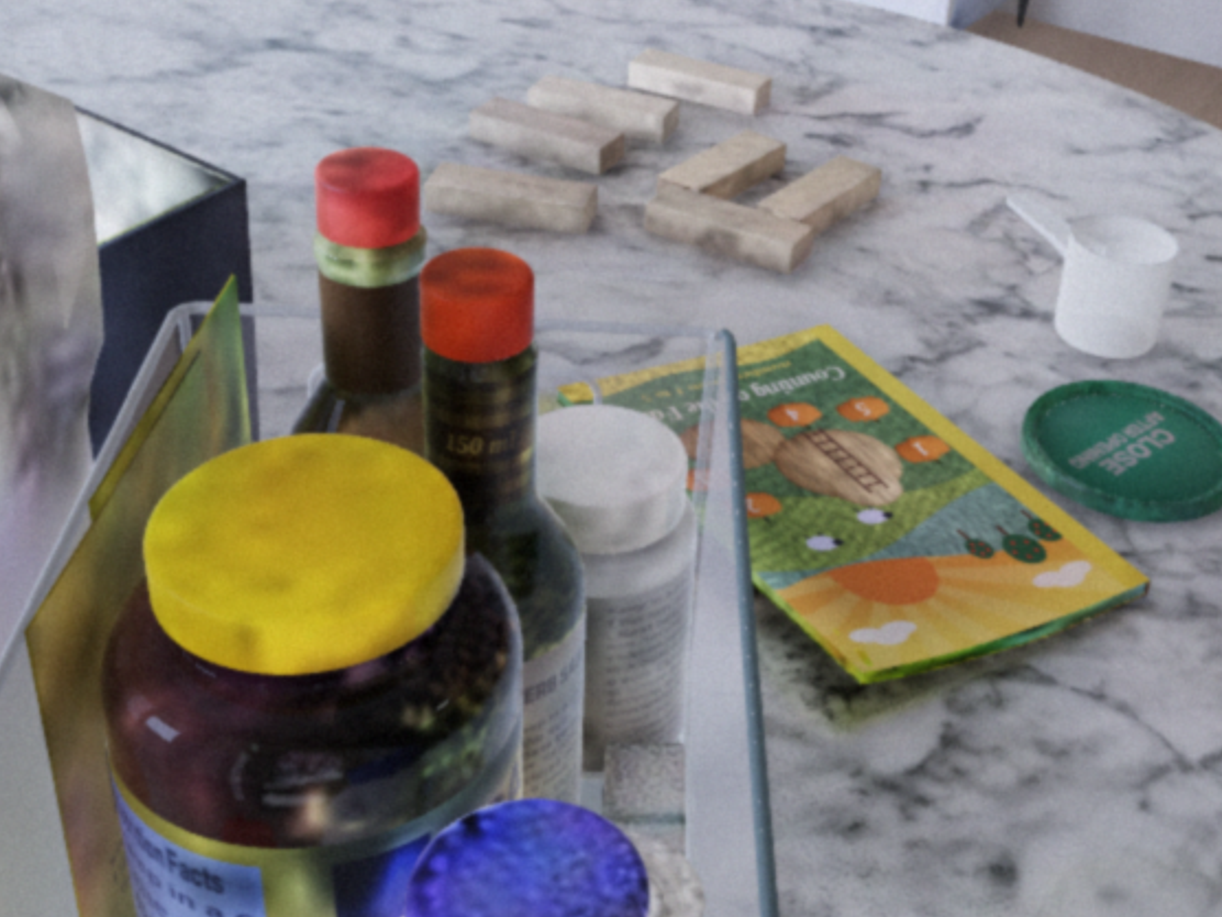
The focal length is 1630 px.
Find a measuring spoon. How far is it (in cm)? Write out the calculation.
Position in the image: (1135, 275)
Endpoints: (1069, 342), (1095, 213)
Span in the image = √((1095 − 1069)² + (342 − 213)²) = 132 px
Physical span ≈ 5.9 cm
Distance from the camera = focal length × physical span ÷ span in the image = 1630 × 5.9 ÷ 132 = 72.9 cm
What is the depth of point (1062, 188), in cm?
85.2
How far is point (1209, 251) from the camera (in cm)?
80.6
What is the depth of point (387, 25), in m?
0.945
